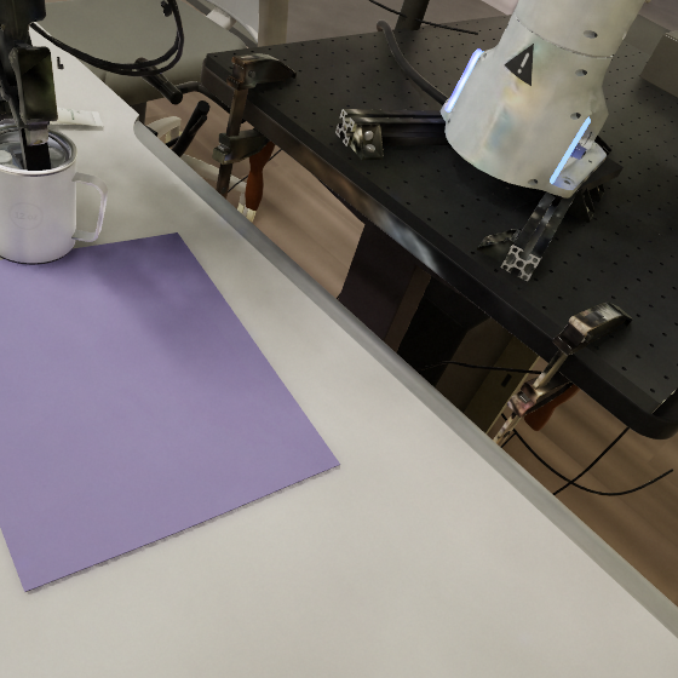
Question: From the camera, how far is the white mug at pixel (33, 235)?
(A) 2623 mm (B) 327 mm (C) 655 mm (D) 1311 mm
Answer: (C) 655 mm

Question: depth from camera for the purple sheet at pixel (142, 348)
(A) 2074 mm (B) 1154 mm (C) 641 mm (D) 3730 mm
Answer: (C) 641 mm

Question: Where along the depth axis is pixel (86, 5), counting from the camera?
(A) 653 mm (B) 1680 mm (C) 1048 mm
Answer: (B) 1680 mm

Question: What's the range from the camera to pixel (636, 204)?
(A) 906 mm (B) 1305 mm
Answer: (A) 906 mm

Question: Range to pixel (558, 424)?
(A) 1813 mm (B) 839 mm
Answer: (A) 1813 mm

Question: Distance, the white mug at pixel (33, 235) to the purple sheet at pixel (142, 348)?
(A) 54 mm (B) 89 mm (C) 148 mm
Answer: (C) 148 mm

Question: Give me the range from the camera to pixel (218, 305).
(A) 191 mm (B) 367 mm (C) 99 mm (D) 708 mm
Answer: (D) 708 mm

